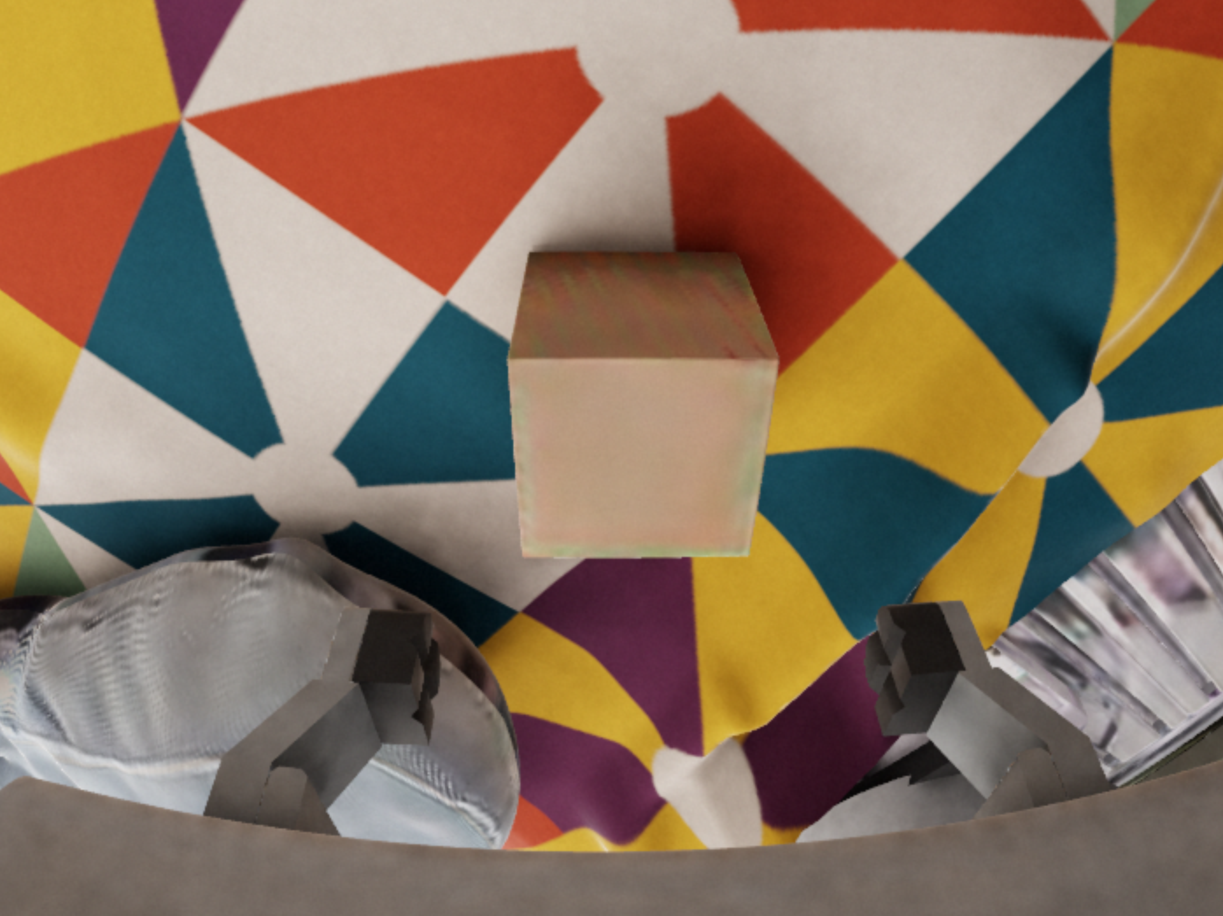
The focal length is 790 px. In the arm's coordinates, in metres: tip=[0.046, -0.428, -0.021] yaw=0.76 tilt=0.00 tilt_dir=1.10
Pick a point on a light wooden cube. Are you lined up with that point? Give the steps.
Light wooden cube: pixel (694, 368)
Spot straight below the gripper: (642, 436)
Offset right in the picture: about 0.011 m
Offset up in the picture: about 0.017 m
Picture right, in the arm's axes = (cos(yaw), sin(yaw)) = (cos(0.76), sin(0.76)) = (0.725, 0.689)
Picture up, in the arm's axes = (-sin(yaw), cos(yaw)) = (-0.689, 0.725)
Move = offset right * picture right + offset up * picture up = 0.011 * (0.725, 0.689) + 0.017 * (-0.689, 0.725) = (-0.004, 0.020) m
Target = tip + move = (0.046, -0.428) + (-0.004, 0.020) = (0.042, -0.408) m
Distance to move = sqrt((-0.004)^2 + 0.020^2) = 0.02040 m
Lined up (within 0.02 m)? 0.02040 >= 0.02, so no
